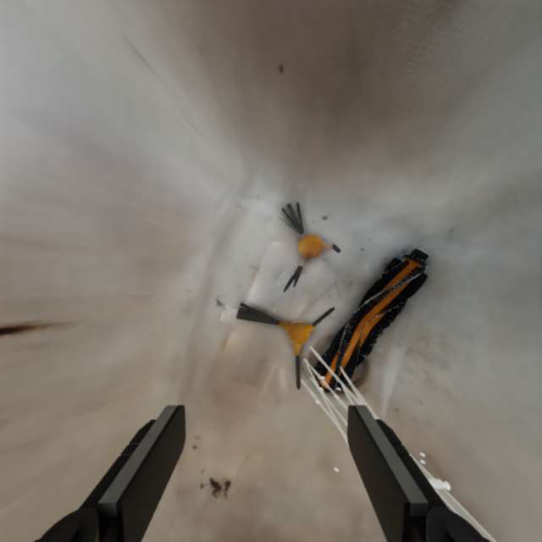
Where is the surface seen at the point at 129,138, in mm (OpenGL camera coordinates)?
(-87, 82, -117)

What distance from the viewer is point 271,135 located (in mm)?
153

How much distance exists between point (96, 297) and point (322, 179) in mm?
207

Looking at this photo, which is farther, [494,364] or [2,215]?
[494,364]

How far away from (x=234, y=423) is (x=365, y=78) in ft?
1.08

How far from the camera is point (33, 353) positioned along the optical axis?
10.6 cm

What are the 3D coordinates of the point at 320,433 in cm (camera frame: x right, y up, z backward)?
(5.9, -19.3, -22.6)

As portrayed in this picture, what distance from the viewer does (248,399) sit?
0.763ft

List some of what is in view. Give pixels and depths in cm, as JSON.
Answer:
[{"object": "side brush", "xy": [299, 334], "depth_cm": 22.3}]

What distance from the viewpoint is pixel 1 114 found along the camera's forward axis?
0.08m

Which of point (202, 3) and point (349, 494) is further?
point (349, 494)

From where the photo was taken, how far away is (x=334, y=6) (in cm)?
8.1

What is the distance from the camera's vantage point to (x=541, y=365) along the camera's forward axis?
117mm

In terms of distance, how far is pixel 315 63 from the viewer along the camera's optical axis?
3.97 inches

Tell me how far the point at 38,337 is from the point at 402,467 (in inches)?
7.09

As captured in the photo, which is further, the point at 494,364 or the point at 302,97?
the point at 494,364

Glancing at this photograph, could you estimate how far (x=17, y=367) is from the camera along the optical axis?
0.10 meters

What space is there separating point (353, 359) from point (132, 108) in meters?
0.26
